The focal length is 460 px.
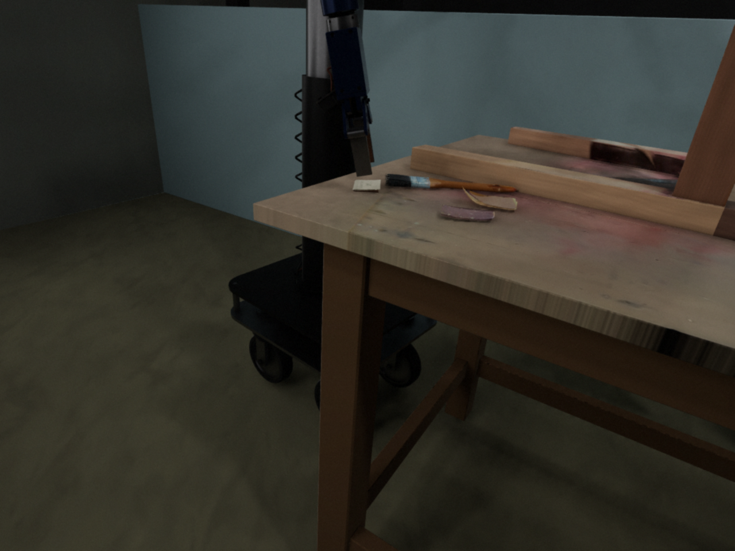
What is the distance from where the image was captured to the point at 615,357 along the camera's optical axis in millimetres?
467

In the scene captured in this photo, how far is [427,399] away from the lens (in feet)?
3.969

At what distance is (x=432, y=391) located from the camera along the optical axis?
1.237m

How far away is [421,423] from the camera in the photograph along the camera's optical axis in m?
1.137

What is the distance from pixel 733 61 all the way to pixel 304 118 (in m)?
0.888

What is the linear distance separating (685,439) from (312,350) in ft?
3.201

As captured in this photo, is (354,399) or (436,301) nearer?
(436,301)

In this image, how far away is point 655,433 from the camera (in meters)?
1.164

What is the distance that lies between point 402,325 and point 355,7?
3.220ft

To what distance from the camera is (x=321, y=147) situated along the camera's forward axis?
117.8 centimetres

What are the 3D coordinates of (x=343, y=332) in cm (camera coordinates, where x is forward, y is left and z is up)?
(65.7, 3.4, -8.2)

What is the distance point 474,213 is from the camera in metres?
0.598

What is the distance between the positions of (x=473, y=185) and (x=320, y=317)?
2.174ft

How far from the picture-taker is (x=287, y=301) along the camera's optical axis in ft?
4.314

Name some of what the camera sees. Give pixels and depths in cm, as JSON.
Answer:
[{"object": "orange handled paint brush", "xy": [430, 184], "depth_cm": 70.8}]

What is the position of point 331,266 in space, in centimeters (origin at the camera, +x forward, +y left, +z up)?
(62.6, 5.0, 1.2)

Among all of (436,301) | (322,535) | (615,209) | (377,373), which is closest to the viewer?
(436,301)

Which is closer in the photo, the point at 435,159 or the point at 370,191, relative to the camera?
the point at 370,191
